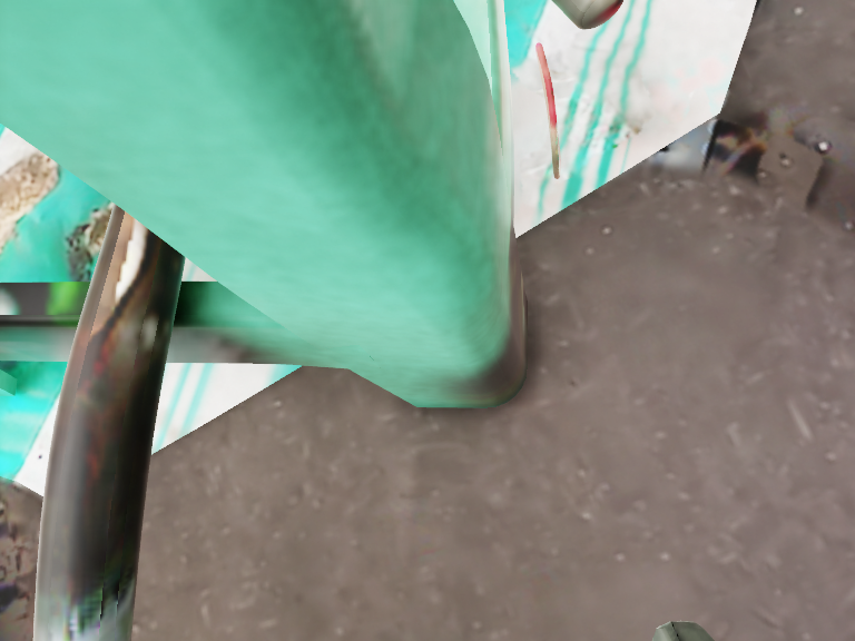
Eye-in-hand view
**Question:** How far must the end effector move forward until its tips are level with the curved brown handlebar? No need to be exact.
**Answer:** Ignoring sideways offset, the curved brown handlebar is ahead of the fingertips along the gripper's axis by 5 inches.

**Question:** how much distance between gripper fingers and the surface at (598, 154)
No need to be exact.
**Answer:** The gap between the jaw tips and the surface at (598, 154) is about 13 inches.

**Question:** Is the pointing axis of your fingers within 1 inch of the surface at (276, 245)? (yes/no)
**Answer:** No

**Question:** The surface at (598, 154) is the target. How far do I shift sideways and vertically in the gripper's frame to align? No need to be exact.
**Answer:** To center the surface at (598, 154) on the tool axis, the gripper moves 4 inches to the right and 1 inch down.

